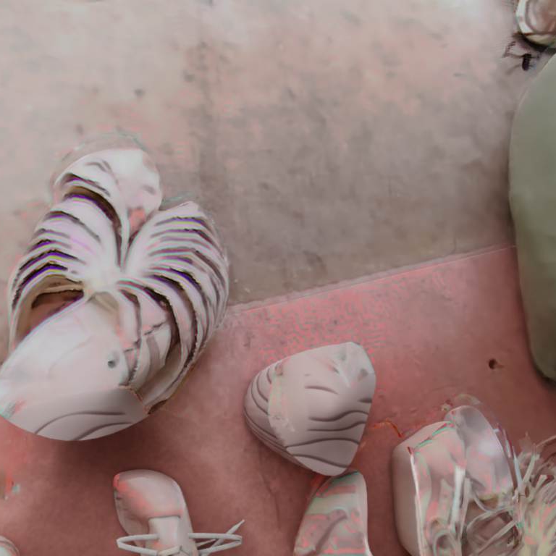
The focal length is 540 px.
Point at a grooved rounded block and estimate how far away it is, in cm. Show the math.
Position in the image: (280, 410)
Edge pixels: (288, 460), (327, 345)
Size in pixels = sqrt((327 - 288)**2 + (460 - 345)**2) = 121 px
Physical size ~ 17.4 cm
Distance from the camera = focal length * physical size / size in pixels = 540 * 17.4 / 121 = 77.7 cm
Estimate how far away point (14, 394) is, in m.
0.731
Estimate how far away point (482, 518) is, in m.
0.747
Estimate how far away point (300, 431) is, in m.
0.745
